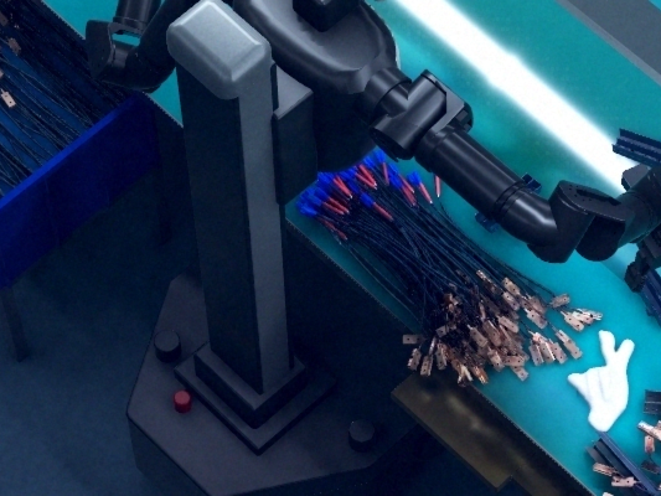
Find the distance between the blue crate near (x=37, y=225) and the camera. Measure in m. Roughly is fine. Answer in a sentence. The range from the camera to the blue crate near (x=37, y=225) is 4.9 meters.
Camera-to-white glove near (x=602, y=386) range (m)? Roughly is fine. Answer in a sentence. The scene depth at the white glove near (x=602, y=386) is 4.4 meters.
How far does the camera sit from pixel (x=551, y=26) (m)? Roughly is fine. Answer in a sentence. The estimated depth of pixel (x=551, y=26) from the camera is 4.8 meters.
